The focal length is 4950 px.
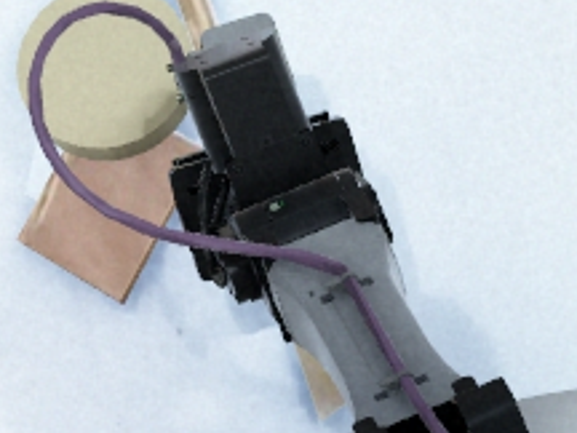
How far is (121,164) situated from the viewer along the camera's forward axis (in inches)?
109.70

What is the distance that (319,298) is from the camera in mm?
2459

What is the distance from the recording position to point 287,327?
2.515 meters

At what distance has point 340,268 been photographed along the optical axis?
8.073 ft

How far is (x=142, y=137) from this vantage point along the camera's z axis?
276.3 centimetres

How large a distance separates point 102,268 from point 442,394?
0.455m

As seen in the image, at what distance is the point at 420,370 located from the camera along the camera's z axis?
7.819 feet

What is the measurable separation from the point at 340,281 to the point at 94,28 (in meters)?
0.389

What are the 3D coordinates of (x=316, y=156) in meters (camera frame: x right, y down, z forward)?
(0.015, -0.031, 2.574)

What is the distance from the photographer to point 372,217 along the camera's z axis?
249.8 centimetres

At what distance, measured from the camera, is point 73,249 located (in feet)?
9.127

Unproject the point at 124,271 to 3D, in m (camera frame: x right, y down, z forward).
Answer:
(-0.092, 0.031, 2.776)

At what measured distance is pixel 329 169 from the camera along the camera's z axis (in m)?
2.701

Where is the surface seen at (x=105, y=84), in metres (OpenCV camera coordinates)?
(-0.103, -0.074, 2.776)

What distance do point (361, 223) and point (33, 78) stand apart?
187mm

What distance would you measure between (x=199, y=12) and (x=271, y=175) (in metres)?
0.264
